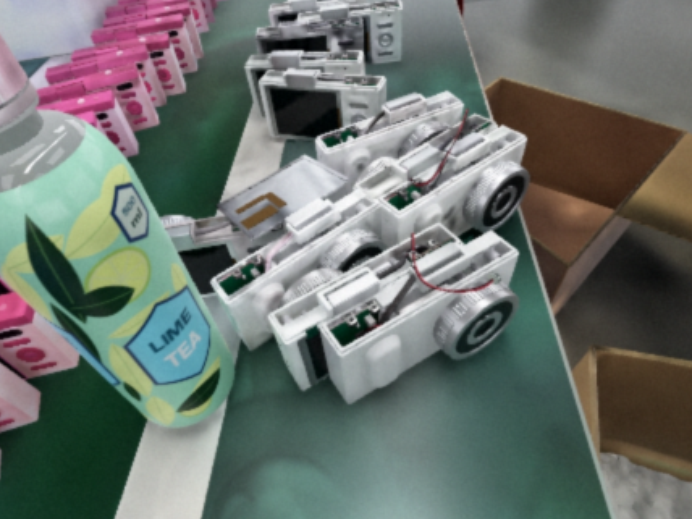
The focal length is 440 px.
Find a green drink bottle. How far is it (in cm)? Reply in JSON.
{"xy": [167, 356], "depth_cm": 21.2}
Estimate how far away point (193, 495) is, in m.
0.242
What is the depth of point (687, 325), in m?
1.048
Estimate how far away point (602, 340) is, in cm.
105.2
